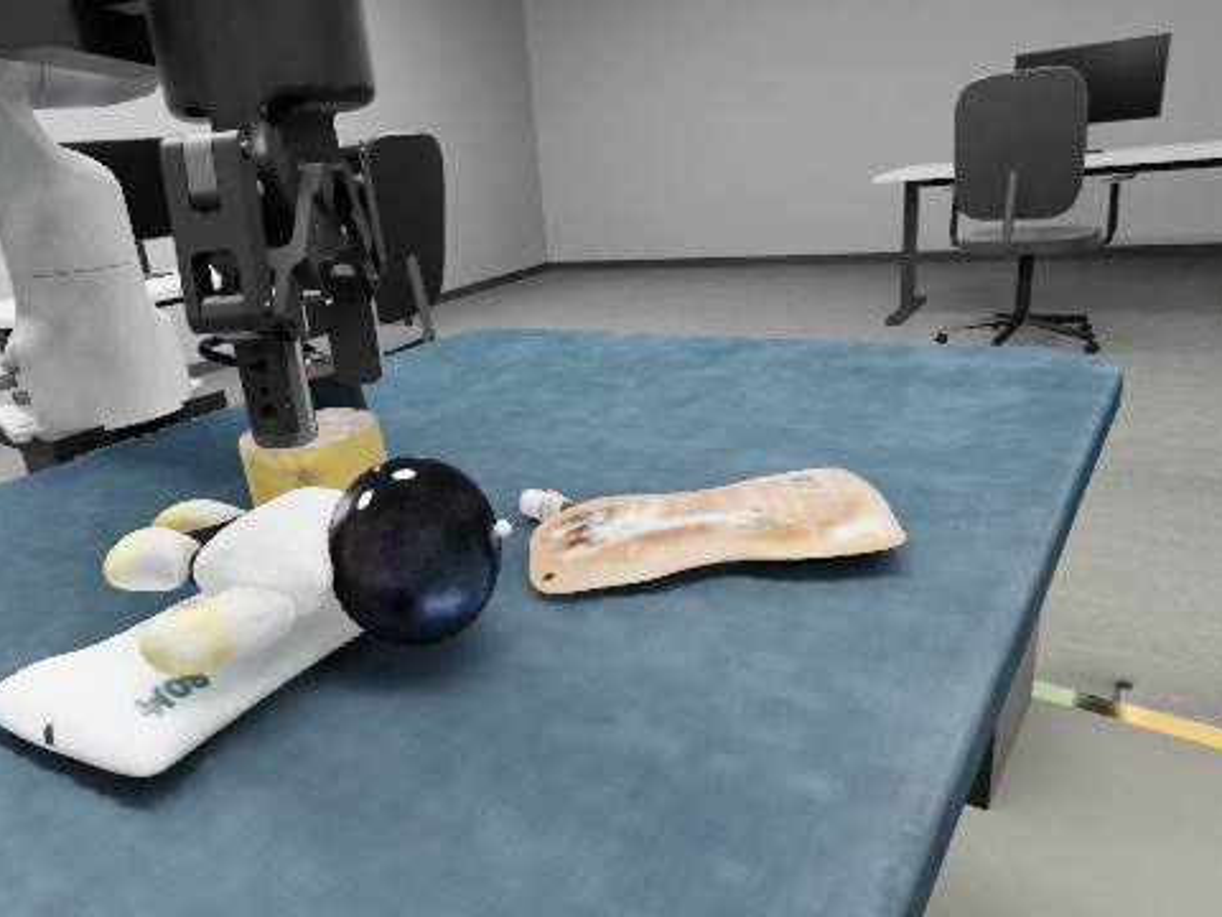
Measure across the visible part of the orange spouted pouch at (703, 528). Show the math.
Real span ≈ 18.4 cm
Edges: (529, 552), (888, 504)
Span in the image = √((888 − 529)² + (552 − 504)²) = 362 px
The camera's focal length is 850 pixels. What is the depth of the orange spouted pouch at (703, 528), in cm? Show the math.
Depth = focal length × real span / span in the image = 850 × 18.4 / 362 = 43.2 cm
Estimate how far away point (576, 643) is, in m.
0.372
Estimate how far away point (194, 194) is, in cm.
25.4
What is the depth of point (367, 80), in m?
0.299
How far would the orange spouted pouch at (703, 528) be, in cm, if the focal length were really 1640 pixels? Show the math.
Depth = focal length × real span / span in the image = 1640 × 18.4 / 362 = 83.4 cm
